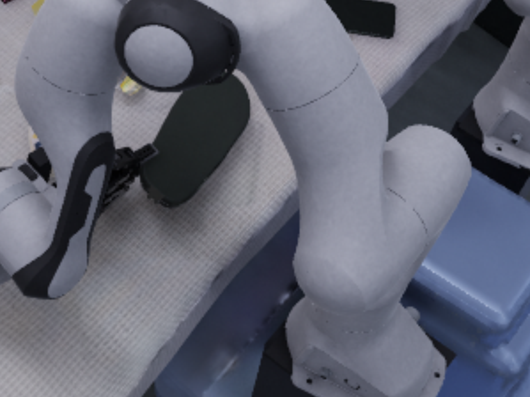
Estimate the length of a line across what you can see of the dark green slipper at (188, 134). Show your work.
True span ≈ 10.6 cm
Edges: (165, 118), (223, 159)
Apparent span = √((223 − 165)² + (159 − 118)²) = 71 px
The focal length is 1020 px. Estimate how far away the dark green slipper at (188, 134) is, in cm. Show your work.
Distance = focal length × true span ÷ apparent span = 1020 × 10.6 ÷ 71 = 152.3 cm
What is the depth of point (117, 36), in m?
0.967
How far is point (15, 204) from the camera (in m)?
1.238
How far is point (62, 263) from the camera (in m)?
1.211
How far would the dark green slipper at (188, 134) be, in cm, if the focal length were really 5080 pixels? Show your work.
Distance = focal length × true span ÷ apparent span = 5080 × 10.6 ÷ 71 = 758.4 cm
